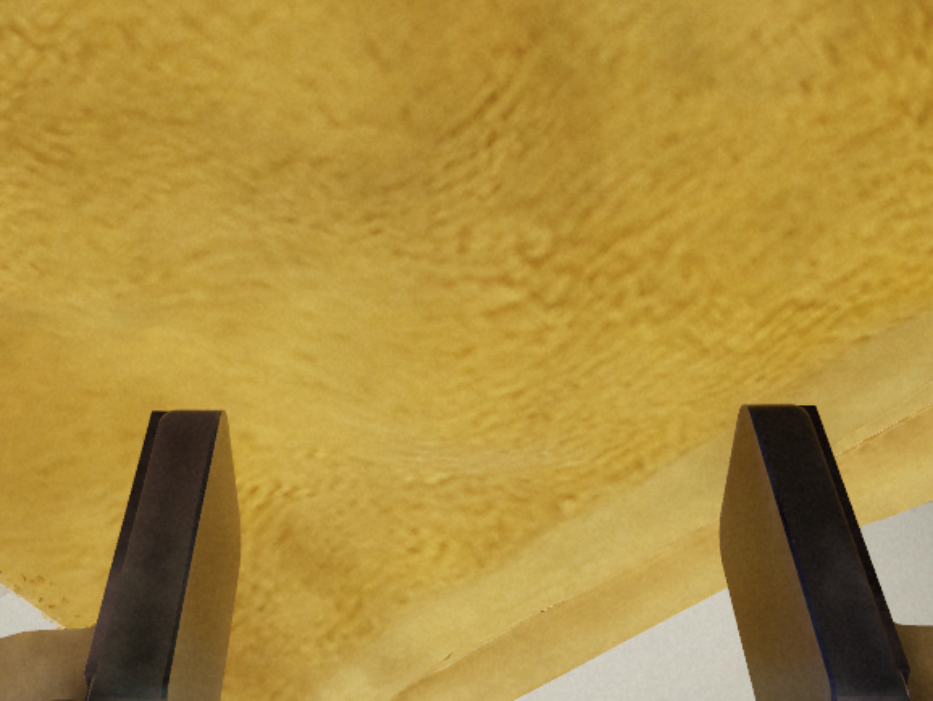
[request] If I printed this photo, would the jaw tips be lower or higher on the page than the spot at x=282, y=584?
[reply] The jaw tips are higher in the photo.
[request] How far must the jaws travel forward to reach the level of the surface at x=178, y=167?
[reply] The surface at x=178, y=167 is 18 millimeters ahead.
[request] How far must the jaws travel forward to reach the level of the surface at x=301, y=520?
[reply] The surface at x=301, y=520 is 33 millimeters ahead.
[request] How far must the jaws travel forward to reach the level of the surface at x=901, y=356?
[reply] The surface at x=901, y=356 is 27 millimeters ahead.
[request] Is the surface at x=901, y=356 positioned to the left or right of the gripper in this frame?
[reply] I'd say right.
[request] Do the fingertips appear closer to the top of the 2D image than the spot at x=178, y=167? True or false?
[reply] False.
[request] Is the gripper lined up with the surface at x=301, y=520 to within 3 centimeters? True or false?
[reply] False.
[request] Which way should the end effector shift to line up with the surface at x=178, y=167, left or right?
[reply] Should be left.
